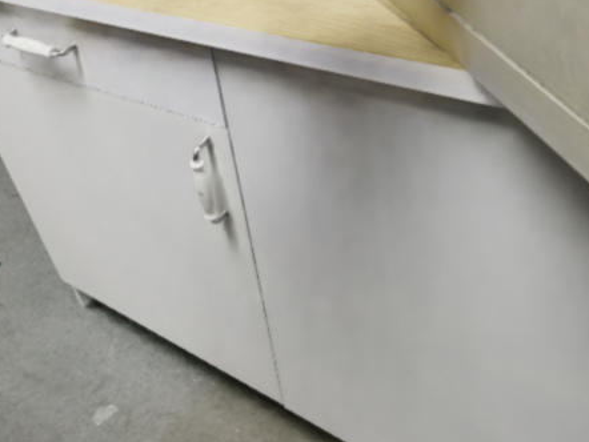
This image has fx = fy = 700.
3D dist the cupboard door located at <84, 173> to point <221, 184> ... 32.5 cm
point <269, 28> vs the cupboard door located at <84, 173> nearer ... Point <269, 28>
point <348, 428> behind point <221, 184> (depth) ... 26.3 cm
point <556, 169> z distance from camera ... 64.1 cm
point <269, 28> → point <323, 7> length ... 5.7 cm
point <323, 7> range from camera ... 69.4 cm
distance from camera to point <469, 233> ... 74.4 cm
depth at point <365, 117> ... 71.2 cm
